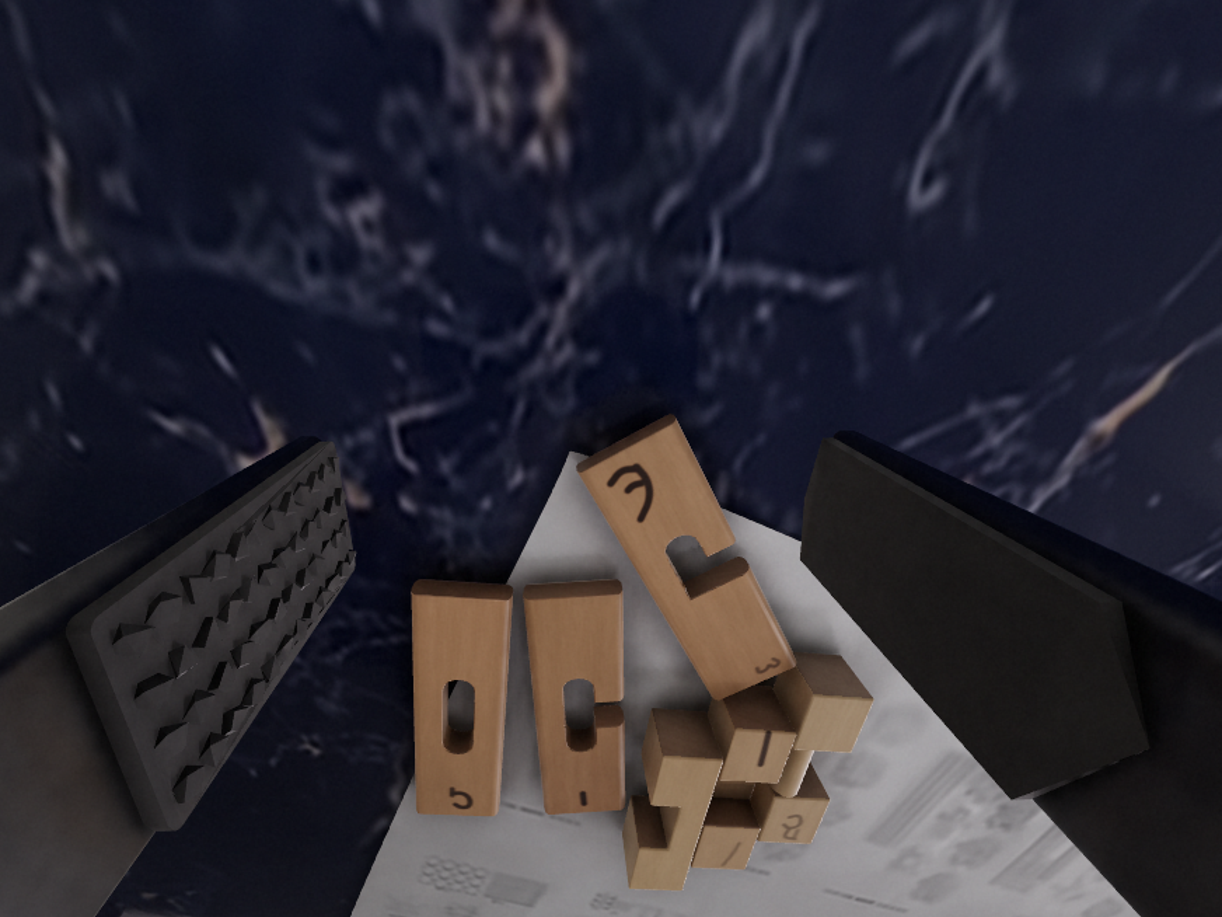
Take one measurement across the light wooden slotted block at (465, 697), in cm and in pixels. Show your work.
True size ≈ 2.8 cm
Opposite edges: (413, 697), (505, 697)
Size in pixels = 505 - 413 = 92 px
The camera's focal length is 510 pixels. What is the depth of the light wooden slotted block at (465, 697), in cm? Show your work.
Depth = focal length × true size / size in pixels = 510 × 2.8 / 92 = 15.5 cm
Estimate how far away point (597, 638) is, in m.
0.153
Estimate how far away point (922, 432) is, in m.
0.145
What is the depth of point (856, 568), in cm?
7.9
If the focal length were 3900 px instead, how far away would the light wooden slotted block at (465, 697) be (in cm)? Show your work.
Depth = focal length × true size / size in pixels = 3900 × 2.8 / 92 = 118.7 cm
